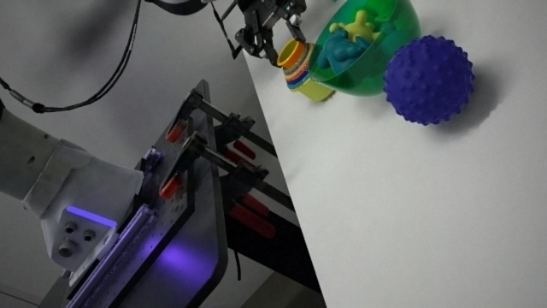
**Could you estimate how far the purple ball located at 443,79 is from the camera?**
~41.6 cm

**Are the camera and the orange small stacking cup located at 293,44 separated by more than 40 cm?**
yes

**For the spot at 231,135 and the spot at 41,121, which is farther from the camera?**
the spot at 41,121

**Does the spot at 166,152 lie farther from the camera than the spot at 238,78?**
no

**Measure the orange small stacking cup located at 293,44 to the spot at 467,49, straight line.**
~28.5 cm

